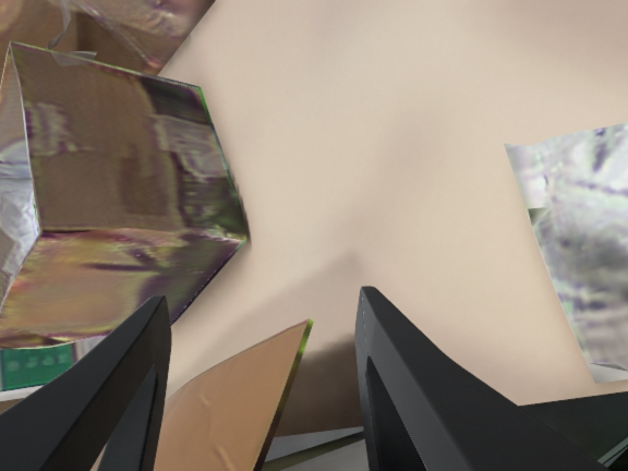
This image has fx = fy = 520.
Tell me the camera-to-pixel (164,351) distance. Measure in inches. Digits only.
4.3
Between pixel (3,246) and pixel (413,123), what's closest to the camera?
pixel (413,123)
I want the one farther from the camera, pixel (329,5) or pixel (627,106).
pixel (329,5)
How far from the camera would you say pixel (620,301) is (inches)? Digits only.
9.4
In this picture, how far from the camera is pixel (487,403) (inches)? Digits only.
2.7
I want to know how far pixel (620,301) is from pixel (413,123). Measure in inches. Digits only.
6.1
